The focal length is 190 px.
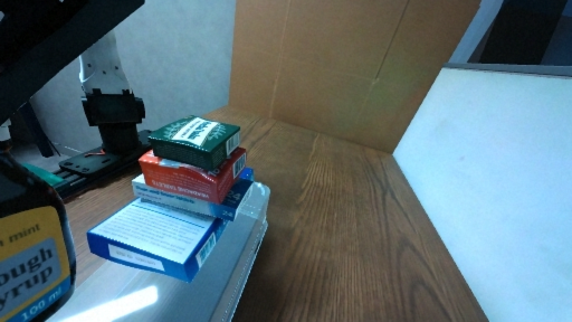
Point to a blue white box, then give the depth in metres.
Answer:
(120, 236), 0.177 metres

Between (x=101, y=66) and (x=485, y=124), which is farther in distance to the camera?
(x=485, y=124)

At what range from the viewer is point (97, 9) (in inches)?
2.88

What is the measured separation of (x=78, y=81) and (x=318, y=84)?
135.9 centimetres

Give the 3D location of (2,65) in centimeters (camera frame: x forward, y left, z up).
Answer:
(6.6, 9.8, 3.3)

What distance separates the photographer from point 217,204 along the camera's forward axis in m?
0.192

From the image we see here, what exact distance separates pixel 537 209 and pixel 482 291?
0.167 metres

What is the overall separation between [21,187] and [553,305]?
527 mm

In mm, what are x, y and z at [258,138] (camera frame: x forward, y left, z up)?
(703, 100, 84)

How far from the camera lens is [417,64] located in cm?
69.7

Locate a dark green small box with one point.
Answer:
[213, 143]

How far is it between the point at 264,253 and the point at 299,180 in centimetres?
24.2

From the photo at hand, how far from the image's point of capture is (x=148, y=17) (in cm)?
85.2

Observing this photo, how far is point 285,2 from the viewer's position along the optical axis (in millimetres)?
699

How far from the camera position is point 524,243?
0.305m

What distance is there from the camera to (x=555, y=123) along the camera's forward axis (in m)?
0.313

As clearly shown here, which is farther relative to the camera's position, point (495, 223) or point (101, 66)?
point (495, 223)

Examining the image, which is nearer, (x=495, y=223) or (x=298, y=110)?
(x=495, y=223)

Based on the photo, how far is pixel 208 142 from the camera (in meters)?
0.178
